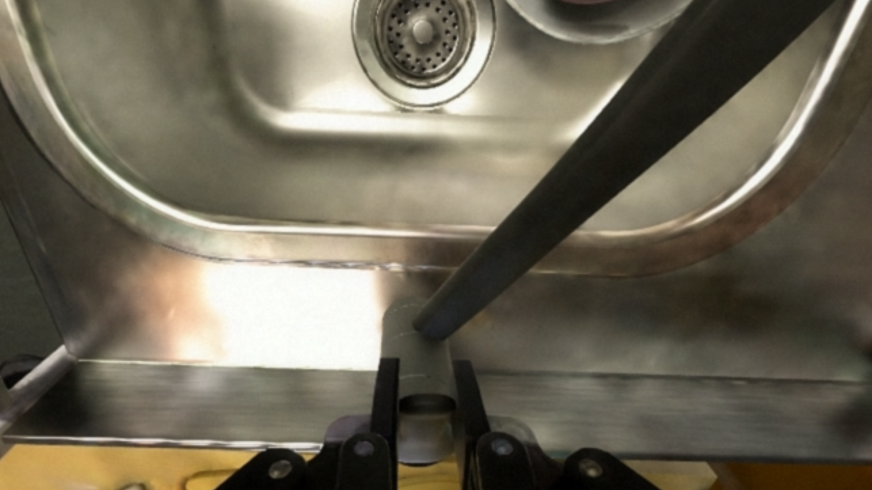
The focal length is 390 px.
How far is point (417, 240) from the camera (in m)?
0.245
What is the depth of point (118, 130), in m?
0.239
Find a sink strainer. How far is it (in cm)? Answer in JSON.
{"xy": [434, 41], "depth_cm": 35.0}
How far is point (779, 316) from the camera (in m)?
0.278
